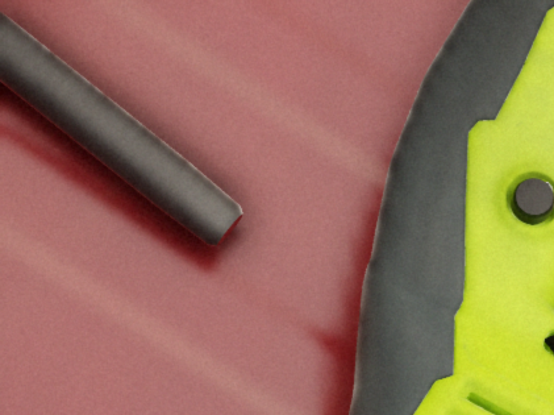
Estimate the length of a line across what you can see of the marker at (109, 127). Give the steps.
True span ≈ 1.5 cm
Edge pixels: (90, 152), (124, 110)
Span in the image = sqrt((124 - 90)^2 + (152 - 110)^2) = 54 px
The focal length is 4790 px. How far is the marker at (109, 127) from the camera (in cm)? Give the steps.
Depth = focal length * true span / span in the image = 4790 * 1.5 / 54 = 133.1 cm
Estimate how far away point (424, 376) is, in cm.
122.8
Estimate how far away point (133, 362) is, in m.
1.27
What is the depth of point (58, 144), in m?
1.29
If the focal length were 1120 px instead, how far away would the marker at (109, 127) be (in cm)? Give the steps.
Depth = focal length * true span / span in the image = 1120 * 1.5 / 54 = 31.1 cm
